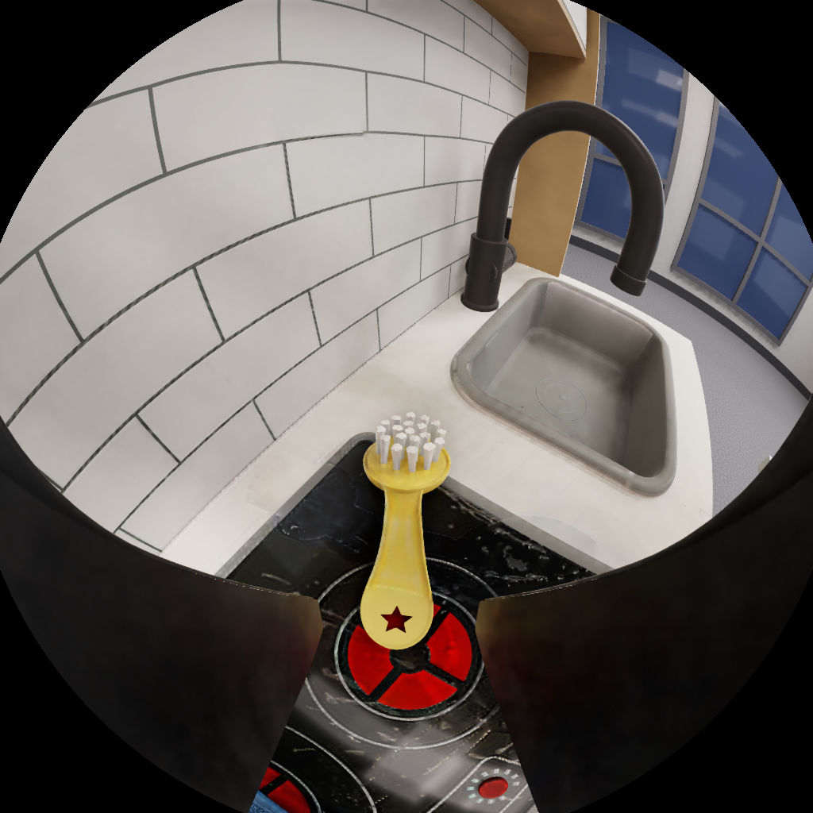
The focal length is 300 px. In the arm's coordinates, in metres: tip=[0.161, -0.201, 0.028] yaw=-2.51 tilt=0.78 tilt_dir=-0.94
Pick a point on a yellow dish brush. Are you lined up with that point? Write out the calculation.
Yellow dish brush: at (398, 563)
Where the gripper would land if lowered vertically: (401, 618)
Offset right in the picture ≈ 0.000 m
Offset up in the picture ≈ 0.024 m
Picture right, in the arm's axes = (cos(yaw), sin(yaw)) = (cos(-2.51), sin(-2.51)) = (-0.807, -0.590)
Picture up, in the arm's axes = (-sin(yaw), cos(yaw)) = (0.590, -0.807)
Move = offset right * picture right + offset up * picture up = 0.000 * (-0.807, -0.590) + 0.024 * (0.590, -0.807) = (0.014, -0.019) m
New position = tip + move = (0.161, -0.201) + (0.014, -0.019) = (0.175, -0.220) m
Distance to move = sqrt(0.014^2 + (-0.019)^2) = 0.024 m
Lined up (within 0.02 m)? 0.024 >= 0.02, so no
